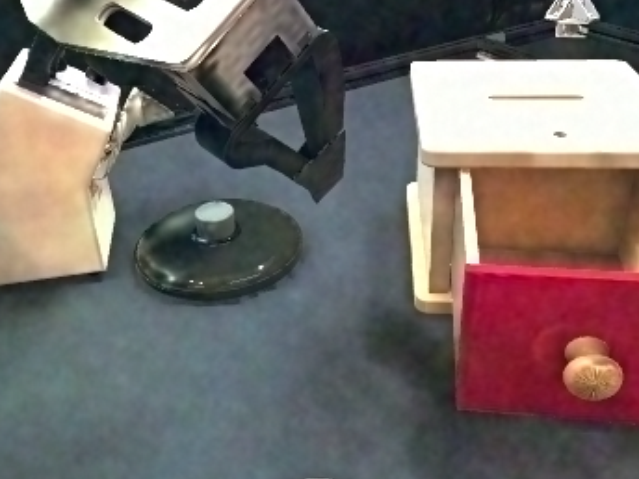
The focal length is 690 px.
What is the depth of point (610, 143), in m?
0.365
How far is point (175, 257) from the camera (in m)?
0.446
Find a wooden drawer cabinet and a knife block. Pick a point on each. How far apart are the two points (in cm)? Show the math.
Wooden drawer cabinet: at (613, 288), depth ≈ 29.0 cm
Knife block: at (36, 229), depth ≈ 42.9 cm
Difference in the image plane ≈ 30.0 cm
Depth difference = 42.9 − 29.0 = 13.9 cm
Distance = √(difference in the image plane² + depth difference²) = √(30.0² + 13.9²) = 33.1 cm
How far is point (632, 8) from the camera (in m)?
0.866
